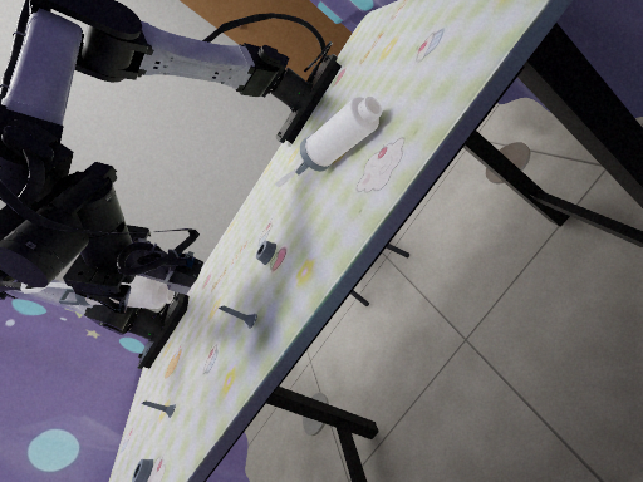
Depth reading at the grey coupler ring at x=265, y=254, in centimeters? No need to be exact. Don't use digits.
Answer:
Fifty-five centimetres
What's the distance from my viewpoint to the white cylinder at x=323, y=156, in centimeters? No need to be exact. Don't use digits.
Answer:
Fifty centimetres
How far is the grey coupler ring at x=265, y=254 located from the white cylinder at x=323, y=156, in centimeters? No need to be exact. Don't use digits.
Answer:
Sixteen centimetres
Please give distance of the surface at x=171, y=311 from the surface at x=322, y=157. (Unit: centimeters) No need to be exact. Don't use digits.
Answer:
Fifty-eight centimetres
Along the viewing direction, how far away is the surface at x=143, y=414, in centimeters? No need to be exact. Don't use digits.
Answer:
Seventy-four centimetres
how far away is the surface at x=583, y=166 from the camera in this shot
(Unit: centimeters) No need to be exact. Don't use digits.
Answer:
One hundred eight centimetres
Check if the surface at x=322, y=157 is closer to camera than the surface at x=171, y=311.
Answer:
Yes
